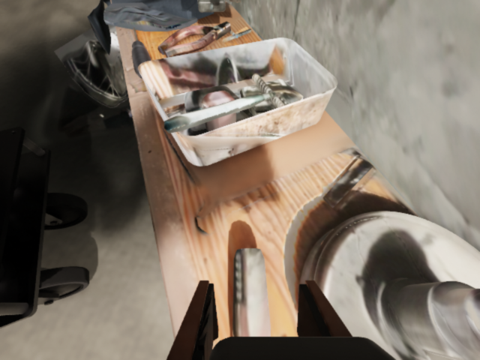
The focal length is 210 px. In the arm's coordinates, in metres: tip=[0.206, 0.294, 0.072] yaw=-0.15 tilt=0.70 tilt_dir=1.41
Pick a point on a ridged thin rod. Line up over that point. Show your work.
Ridged thin rod: pixel (265, 86)
Where the gripper would land: (251, 305)
Gap right in the image ≈ 0.024 m
Gap up in the image ≈ 0.230 m
Image right, in the arm's axes = (cos(yaw), sin(yaw)) = (cos(-0.15), sin(-0.15)) = (0.989, -0.149)
Image up, in the arm's axes = (-sin(yaw), cos(yaw)) = (0.149, 0.989)
Move = gap right × image right + gap up × image up = 0.024 × (0.989, -0.149) + 0.230 × (0.149, 0.989) = (0.058, 0.224) m
New position = tip + move = (0.206, 0.294) + (0.058, 0.224) = (0.264, 0.518) m
Length of the move = √(0.058² + 0.224²) = 0.231 m
Already lined up (within 0.02 m)? 0.231 ≥ 0.02, so no
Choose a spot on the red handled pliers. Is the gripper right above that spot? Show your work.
Red handled pliers: pixel (169, 52)
Where the gripper would land: (251, 305)
Gap right in the image ≈ -0.120 m
Gap up in the image ≈ 0.349 m
Image right, in the arm's axes = (cos(yaw), sin(yaw)) = (cos(-0.15), sin(-0.15)) = (0.989, -0.149)
Image up, in the arm's axes = (-sin(yaw), cos(yaw)) = (0.149, 0.989)
Move = gap right × image right + gap up × image up = -0.120 × (0.989, -0.149) + 0.349 × (0.149, 0.989) = (-0.067, 0.363) m
New position = tip + move = (0.206, 0.294) + (-0.067, 0.363) = (0.139, 0.657) m
Length of the move = √((-0.067)² + 0.363²) = 0.369 m
Lined up (within 0.02 m)? 0.369 ≥ 0.02, so no
